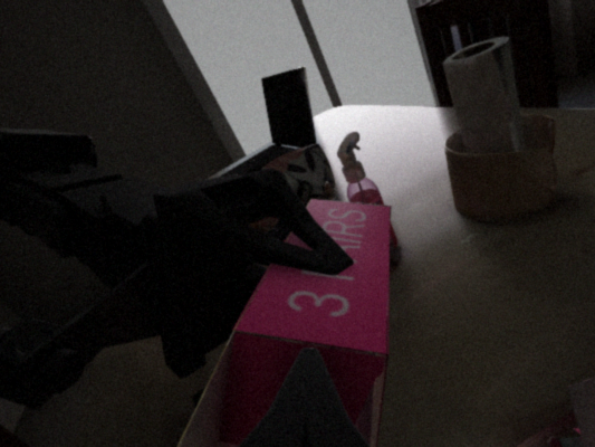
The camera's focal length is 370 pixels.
Prompt: Depth of the roll holder at pixel [527, 171] from the viewer in inches? A rough figure will do.
Response: About 17in.

Prompt: Is the camera closer to the spot at pixel [50, 355] than to the paper towel roll at pixel [487, 64]?
Response: Yep.

Prompt: Estimate the distance that separates the paper towel roll at pixel [487, 64] and the roll holder at pixel [527, 171]. Report lengths in inches. A rough figure will do.
Response: About 5in.

Prompt: Camera-to-spot at pixel [66, 232] range in inches? A rough figure will do.
Response: About 11in.

Prompt: What's the distance to the spot at pixel [290, 92] from the camera position in inches? A rough figure will do.
Response: About 41in.

